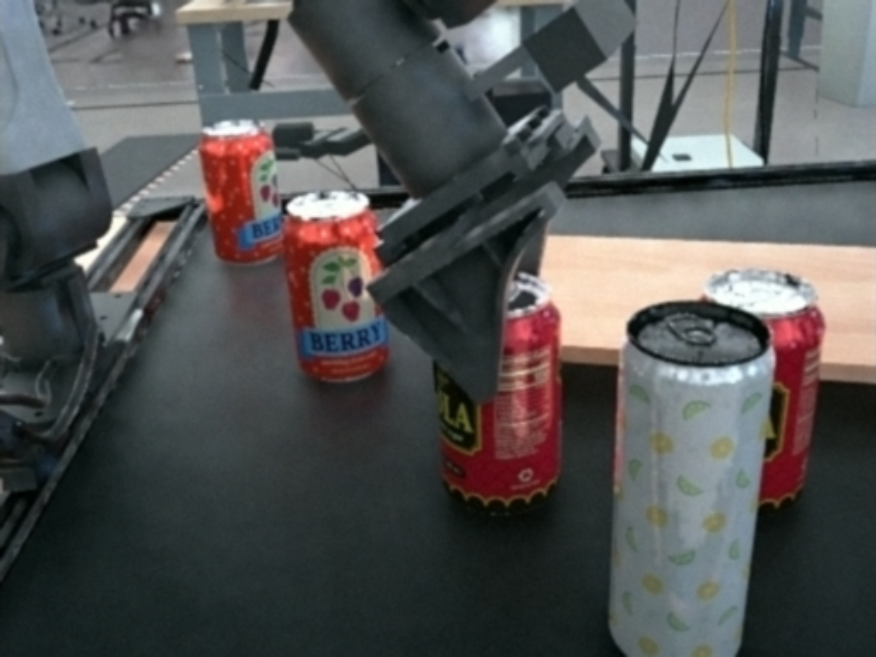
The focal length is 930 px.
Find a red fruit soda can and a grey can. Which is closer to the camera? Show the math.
Red fruit soda can: pixel (254, 207), depth ≈ 83.2 cm
Grey can: pixel (700, 437), depth ≈ 34.3 cm
Compare the depths: 34.3 < 83.2
Answer: grey can
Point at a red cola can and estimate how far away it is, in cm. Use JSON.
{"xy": [512, 461], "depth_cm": 48.3}
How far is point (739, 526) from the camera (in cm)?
36.6
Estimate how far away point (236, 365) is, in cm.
68.5
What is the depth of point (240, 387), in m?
0.655
